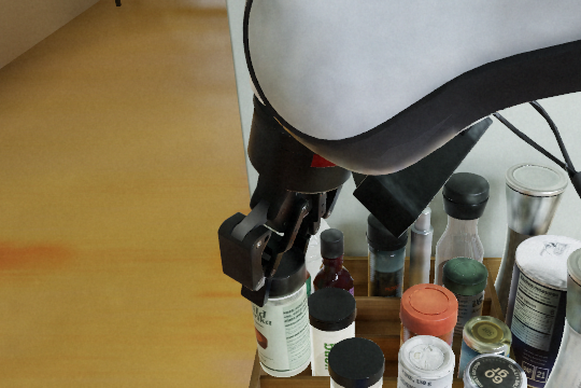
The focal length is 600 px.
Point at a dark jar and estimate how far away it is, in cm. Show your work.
Pixel: (393, 268)
Edges: (368, 270), (403, 271)
Apparent size = sqrt((403 - 368)^2 + (271 - 270)^2) = 35 px
True size ≈ 4.1 cm
Depth = focal length * true size / apparent size = 600 * 4.1 / 35 = 70.3 cm
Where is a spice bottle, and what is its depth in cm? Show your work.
Pixel: (285, 346)
Edges: (256, 336), (309, 328)
Apparent size = sqrt((309 - 256)^2 + (336 - 328)^2) = 54 px
True size ≈ 4.5 cm
Depth = focal length * true size / apparent size = 600 * 4.5 / 54 = 50.0 cm
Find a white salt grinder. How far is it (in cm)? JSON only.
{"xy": [577, 365], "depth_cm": 53.6}
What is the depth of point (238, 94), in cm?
66.0
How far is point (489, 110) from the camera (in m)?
0.18
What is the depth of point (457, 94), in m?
0.18
